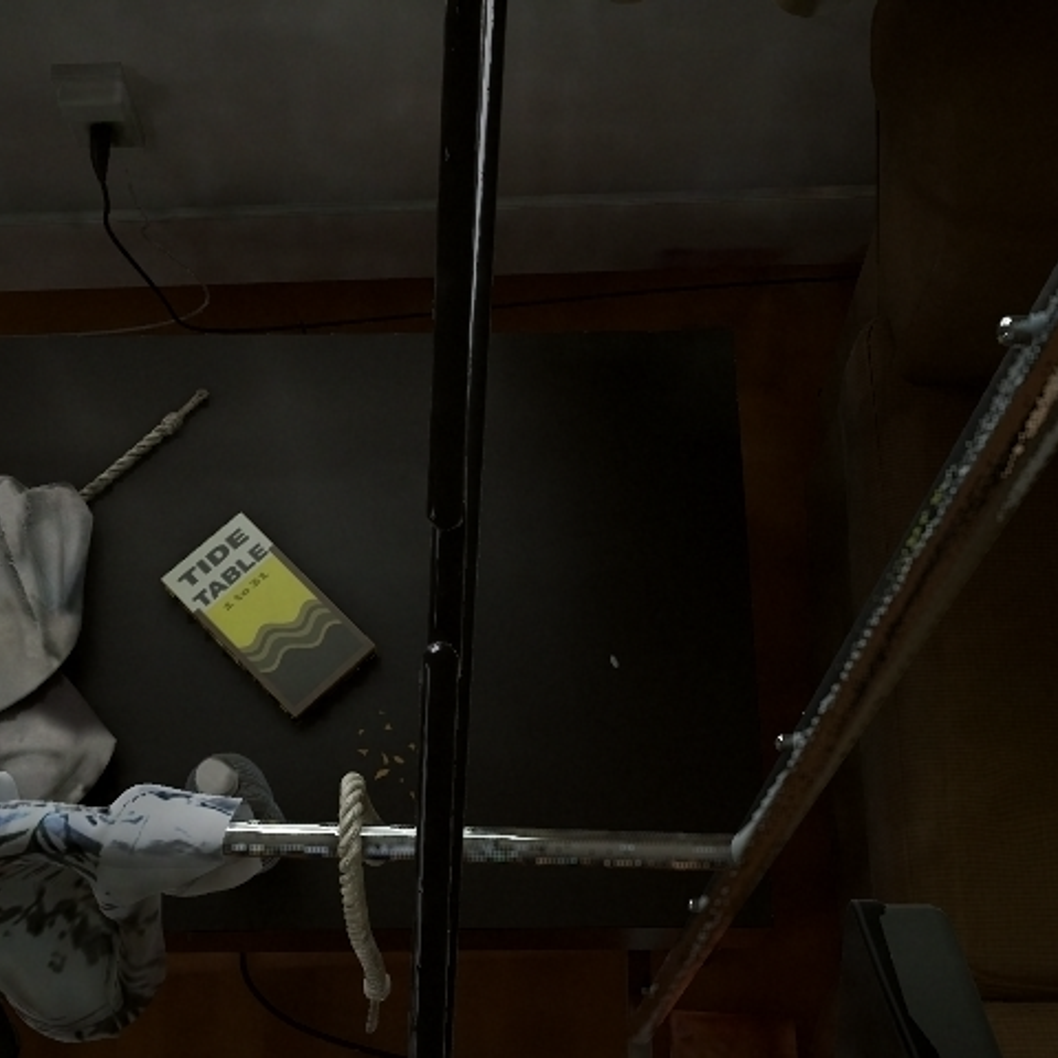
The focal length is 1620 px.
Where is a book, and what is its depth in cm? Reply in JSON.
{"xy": [287, 649], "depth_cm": 138.0}
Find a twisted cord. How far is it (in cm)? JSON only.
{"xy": [117, 470], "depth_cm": 146.3}
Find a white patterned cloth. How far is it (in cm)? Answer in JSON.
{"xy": [38, 935], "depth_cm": 105.8}
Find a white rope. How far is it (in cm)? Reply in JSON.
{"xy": [353, 882], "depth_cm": 90.0}
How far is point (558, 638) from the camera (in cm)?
140.3
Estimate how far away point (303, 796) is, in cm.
134.6
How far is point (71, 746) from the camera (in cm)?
132.9
